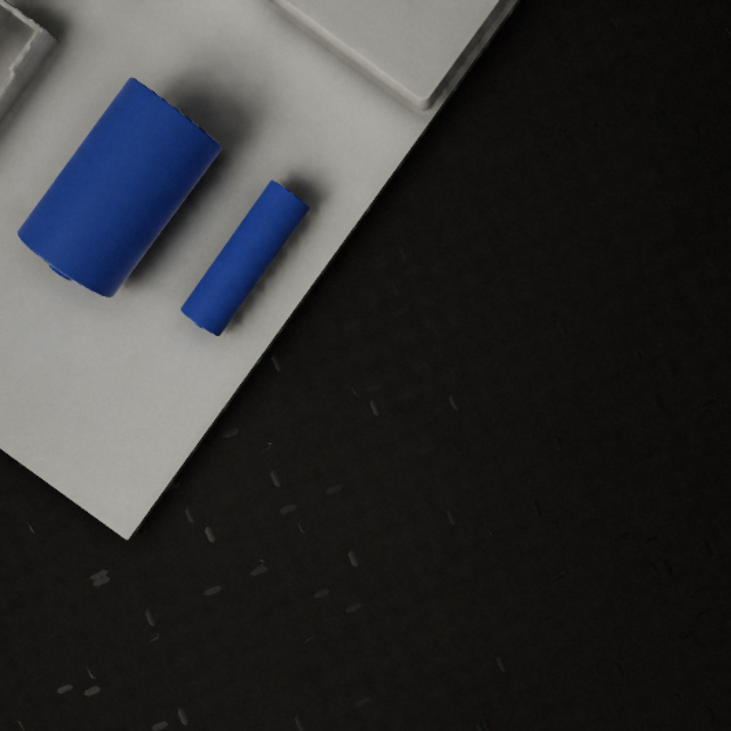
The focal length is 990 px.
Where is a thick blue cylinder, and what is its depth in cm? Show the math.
Position in the image: (84, 199)
Endpoints: (57, 274), (178, 110)
Size in pixels = √((178 - 57)² + (274 - 110)²) = 204 px
Real size ≈ 5.8 cm
Depth = focal length × real size / size in pixels = 990 × 5.8 / 204 = 28.1 cm
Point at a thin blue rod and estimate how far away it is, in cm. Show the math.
Position in the image: (229, 290)
Endpoints: (197, 326), (291, 192)
Size in pixels = √((291 - 197)² + (326 - 192)²) = 164 px
Real size ≈ 5.0 cm
Depth = focal length × real size / size in pixels = 990 × 5.0 / 164 = 30.2 cm
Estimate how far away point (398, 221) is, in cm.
32.4
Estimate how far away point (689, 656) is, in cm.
32.8
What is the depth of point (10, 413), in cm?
32.0
